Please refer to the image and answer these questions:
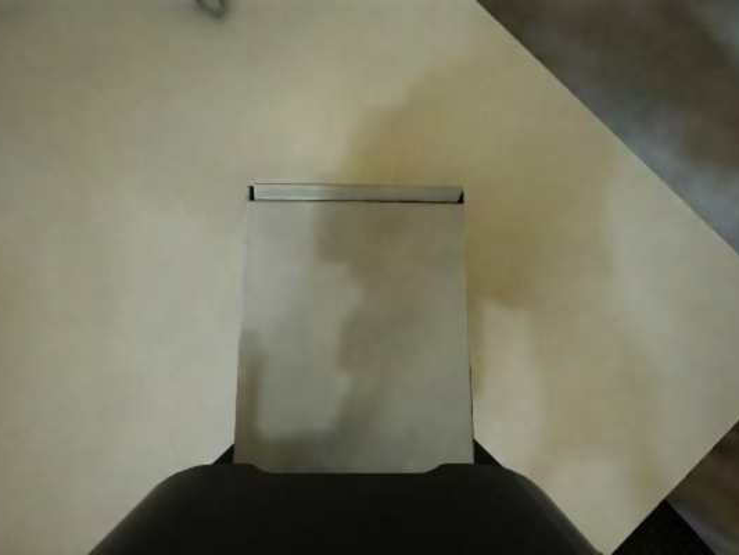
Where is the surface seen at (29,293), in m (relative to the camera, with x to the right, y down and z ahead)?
(-0.224, 0.011, 0.233)

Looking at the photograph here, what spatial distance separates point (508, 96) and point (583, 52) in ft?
0.894

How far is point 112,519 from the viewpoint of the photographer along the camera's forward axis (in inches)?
8.46

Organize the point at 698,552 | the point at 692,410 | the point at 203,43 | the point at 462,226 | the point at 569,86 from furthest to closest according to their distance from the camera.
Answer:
the point at 698,552, the point at 569,86, the point at 203,43, the point at 692,410, the point at 462,226

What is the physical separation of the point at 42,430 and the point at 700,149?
0.648 metres

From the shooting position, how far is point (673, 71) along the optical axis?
389mm

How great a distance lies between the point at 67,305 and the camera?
233mm

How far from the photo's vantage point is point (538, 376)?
23.9cm

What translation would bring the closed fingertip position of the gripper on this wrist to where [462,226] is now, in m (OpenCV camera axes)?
(0.038, -0.082, -0.015)

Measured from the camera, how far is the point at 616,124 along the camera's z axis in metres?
0.477

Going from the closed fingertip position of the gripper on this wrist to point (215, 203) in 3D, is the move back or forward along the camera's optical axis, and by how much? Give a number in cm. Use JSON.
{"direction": "forward", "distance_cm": 10.5}

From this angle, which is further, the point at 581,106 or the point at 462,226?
the point at 581,106

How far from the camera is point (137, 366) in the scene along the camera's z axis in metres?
0.229

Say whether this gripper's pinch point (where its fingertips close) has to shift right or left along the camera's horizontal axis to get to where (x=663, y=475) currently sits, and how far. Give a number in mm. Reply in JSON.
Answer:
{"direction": "right", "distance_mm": 186}

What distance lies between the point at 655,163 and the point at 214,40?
1.690 feet

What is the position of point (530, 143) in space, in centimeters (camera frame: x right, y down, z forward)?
(11.3, -9.5, 26.4)

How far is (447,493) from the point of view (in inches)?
1.34

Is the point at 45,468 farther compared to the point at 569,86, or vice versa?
the point at 569,86

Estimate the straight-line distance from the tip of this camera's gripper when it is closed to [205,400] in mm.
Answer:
130

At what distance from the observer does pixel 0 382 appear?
22.4cm

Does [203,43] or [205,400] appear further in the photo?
[203,43]

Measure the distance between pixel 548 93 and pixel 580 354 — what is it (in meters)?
0.185

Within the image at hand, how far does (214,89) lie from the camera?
0.261 m

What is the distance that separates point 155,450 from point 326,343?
0.178 m

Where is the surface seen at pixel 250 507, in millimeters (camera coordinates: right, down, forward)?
(-10, 20, 31)

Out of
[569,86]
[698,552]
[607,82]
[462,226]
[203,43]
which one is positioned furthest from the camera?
[698,552]

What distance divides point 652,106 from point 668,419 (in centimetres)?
36.6
